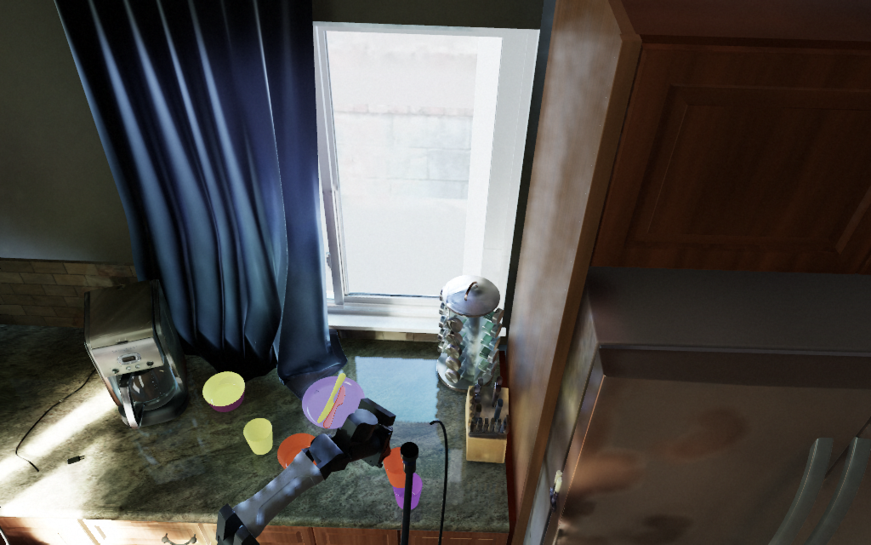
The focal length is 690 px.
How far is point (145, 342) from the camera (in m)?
1.786
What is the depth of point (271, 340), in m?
2.077
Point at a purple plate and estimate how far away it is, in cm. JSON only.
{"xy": [310, 404], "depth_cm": 204.2}
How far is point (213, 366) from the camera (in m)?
2.134
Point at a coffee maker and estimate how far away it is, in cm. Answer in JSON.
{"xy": [140, 323], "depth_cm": 179.6}
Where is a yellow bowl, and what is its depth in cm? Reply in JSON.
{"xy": [224, 385], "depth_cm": 207.1}
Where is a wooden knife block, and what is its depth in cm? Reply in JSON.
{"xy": [479, 408], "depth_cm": 169.0}
